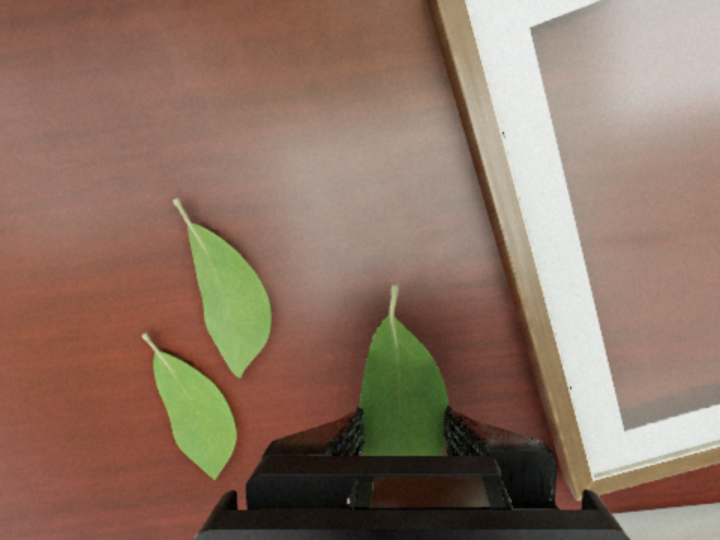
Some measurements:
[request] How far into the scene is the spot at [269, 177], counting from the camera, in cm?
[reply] 22.3 centimeters
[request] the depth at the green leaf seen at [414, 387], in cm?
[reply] 18.2 centimeters
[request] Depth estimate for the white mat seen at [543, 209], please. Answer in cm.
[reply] 18.9 centimeters
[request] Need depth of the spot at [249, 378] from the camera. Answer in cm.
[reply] 25.5 centimeters
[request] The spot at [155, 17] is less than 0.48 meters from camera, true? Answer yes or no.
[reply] yes
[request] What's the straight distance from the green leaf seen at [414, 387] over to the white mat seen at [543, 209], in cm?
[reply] 11.5 centimeters
